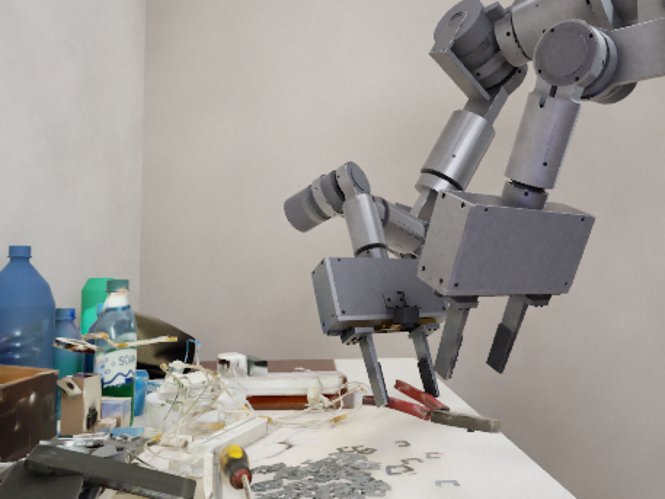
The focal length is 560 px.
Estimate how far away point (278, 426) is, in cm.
88.0
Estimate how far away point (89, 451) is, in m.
0.630
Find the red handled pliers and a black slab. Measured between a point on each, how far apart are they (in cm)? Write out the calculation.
Red handled pliers: at (454, 419), depth: about 56.3 cm
Black slab: at (63, 463), depth: about 55.3 cm
Difference in the image plane: about 38.8 cm
Depth difference = 56.3 - 55.3 = 1.0 cm
Distance = sqrt(difference in the image plane^2 + depth difference^2) = sqrt(38.8^2 + 1.0^2) = 38.8 cm
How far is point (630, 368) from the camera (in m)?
1.737
